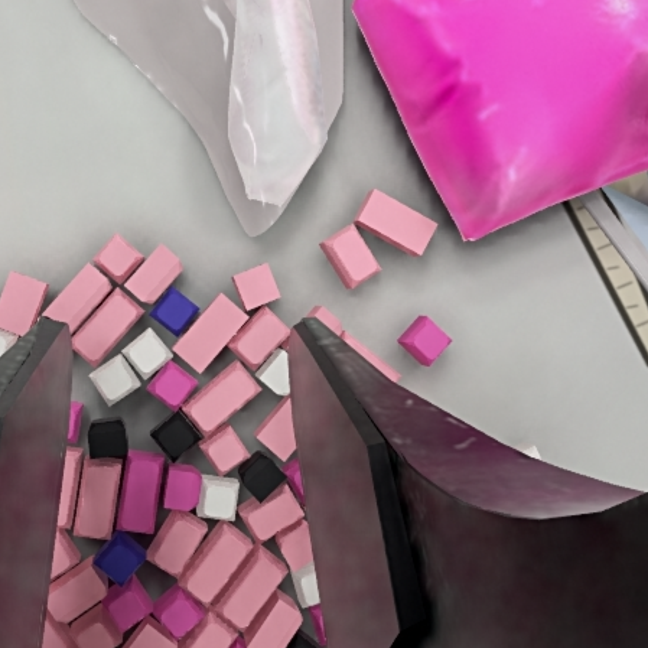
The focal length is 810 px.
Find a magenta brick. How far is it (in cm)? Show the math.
Location: (140, 492)
Opposite edges: (134, 532), (146, 451)
Size in the image = sqrt((146 - 134)^2 + (532 - 451)^2) = 82 px
True size: about 1.7 cm
Depth = focal length * true size / size in the image = 810 * 1.7 / 82 = 16.8 cm
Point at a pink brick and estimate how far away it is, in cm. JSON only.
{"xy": [218, 445], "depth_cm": 17.7}
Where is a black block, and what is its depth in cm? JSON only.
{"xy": [168, 430], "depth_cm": 17.7}
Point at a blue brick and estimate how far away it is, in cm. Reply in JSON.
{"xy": [169, 308], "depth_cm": 17.8}
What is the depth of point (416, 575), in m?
0.084
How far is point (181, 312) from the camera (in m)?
0.178
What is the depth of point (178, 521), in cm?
17.6
